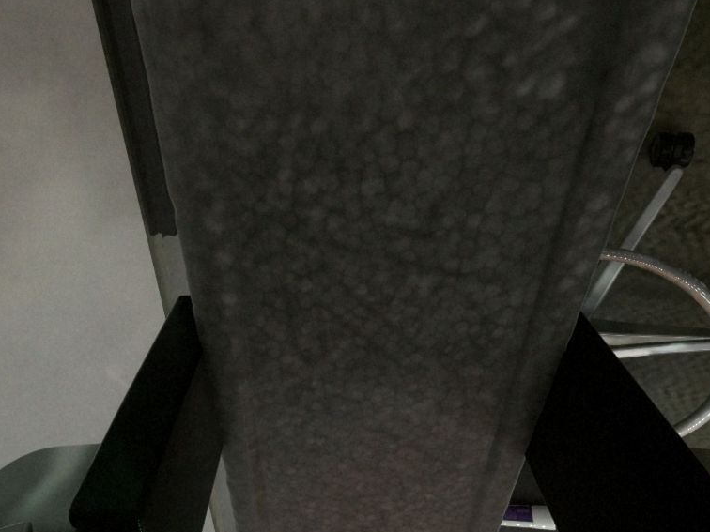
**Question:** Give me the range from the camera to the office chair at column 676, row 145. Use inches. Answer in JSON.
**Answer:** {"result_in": 33.7}

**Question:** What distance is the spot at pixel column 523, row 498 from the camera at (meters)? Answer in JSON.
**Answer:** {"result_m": 0.417}

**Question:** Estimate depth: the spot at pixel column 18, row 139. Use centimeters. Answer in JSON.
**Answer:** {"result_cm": 12.5}

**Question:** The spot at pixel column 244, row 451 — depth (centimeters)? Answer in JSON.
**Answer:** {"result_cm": 7.0}

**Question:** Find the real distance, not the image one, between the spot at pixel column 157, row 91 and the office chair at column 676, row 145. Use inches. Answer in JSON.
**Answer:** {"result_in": 40.1}

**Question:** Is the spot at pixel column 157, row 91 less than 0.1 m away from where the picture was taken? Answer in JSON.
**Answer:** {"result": true}

